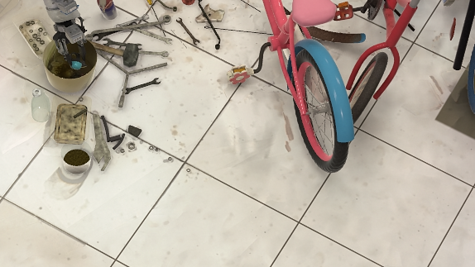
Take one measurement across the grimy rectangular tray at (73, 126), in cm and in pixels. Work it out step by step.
True span ~ 11.8 cm
Opposite edges: (50, 117), (90, 121)
Span in pixels = sqrt((90 - 50)**2 + (121 - 117)**2) = 40 px
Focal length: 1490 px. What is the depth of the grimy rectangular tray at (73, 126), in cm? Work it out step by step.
Depth = focal length * true span / span in pixels = 1490 * 11.8 / 40 = 439.6 cm
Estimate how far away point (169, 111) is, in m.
4.511
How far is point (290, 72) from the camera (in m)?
4.475
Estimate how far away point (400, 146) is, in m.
4.494
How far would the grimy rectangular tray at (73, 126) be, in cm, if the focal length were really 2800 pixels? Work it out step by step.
Depth = focal length * true span / span in pixels = 2800 * 11.8 / 40 = 826.0 cm
